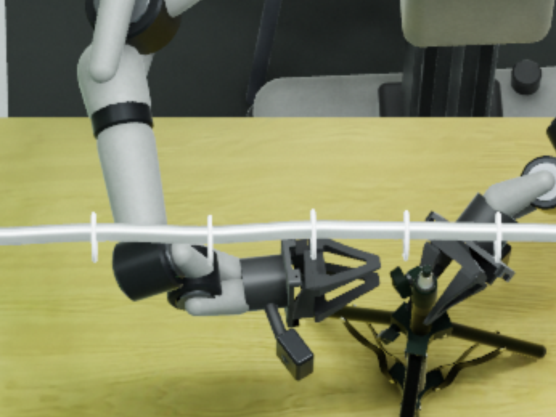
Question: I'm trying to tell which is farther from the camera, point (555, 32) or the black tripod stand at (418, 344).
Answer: point (555, 32)

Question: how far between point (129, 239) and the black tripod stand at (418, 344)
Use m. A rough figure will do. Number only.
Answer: 0.8

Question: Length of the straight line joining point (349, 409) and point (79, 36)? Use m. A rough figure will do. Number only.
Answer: 1.2

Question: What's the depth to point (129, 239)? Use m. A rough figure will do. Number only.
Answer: 3.6

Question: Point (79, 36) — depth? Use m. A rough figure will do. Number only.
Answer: 5.5

